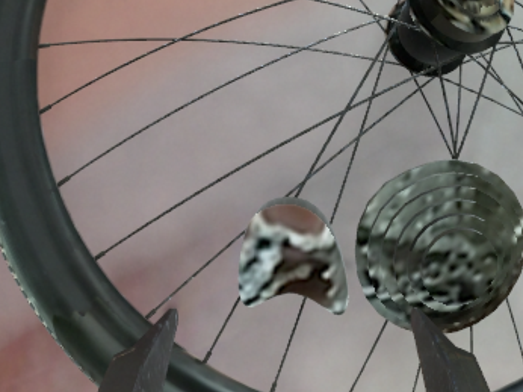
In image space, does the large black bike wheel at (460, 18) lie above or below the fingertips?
In the picture, the large black bike wheel at (460, 18) is above the fingertips.
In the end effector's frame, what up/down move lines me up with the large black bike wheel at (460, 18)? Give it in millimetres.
The up/down offset of the large black bike wheel at (460, 18) from the tool axis, in the tool frame, is 115 mm up.
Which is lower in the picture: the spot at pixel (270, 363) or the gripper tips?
The spot at pixel (270, 363) is lower in the picture.
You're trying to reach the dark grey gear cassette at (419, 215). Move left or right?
It's right for the dark grey gear cassette at (419, 215).
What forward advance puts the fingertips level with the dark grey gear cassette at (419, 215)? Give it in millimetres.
Roughly 63 mm.
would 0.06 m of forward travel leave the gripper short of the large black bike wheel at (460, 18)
Yes
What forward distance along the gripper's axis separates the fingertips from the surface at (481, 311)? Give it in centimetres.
About 5.1 cm along the axis.
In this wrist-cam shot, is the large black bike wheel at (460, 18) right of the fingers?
Yes
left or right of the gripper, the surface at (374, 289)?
That's right.
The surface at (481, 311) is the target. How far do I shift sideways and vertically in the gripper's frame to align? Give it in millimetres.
The sideways and vertical offset from the gripper's axis to the surface at (481, 311) is 121 mm right and 55 mm down.
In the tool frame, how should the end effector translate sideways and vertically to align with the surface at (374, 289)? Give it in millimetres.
To center the surface at (374, 289) on the tool axis, the gripper moves 49 mm right and 47 mm down.
